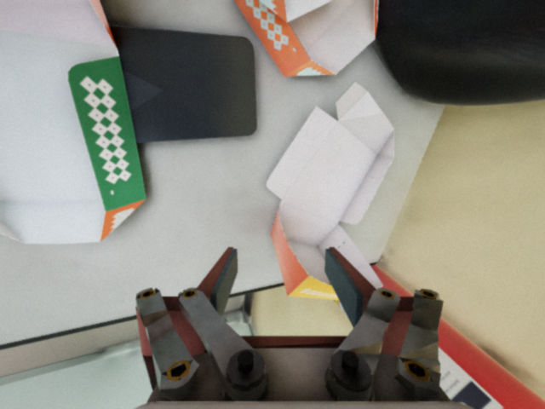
is the black phone located at (205,85) more distant from the lens than pixel (83,289)
[A] Yes
[B] No
Answer:
B
For this image, determine the depth of the half folded cardboard box located at (342,169).
[A] 249 millimetres
[B] 402 millimetres
Answer:
A
Would pixel (51,332) be more than 120 millimetres from the camera in this shot?
[A] Yes
[B] No
Answer:
A
So how far away from us is pixel (120,225) in this picture?
[A] 194 millimetres
[B] 127 millimetres
Answer:
A
Check whether pixel (83,101) lies at a greater depth than pixel (448,384).
[A] No
[B] Yes
Answer:
A
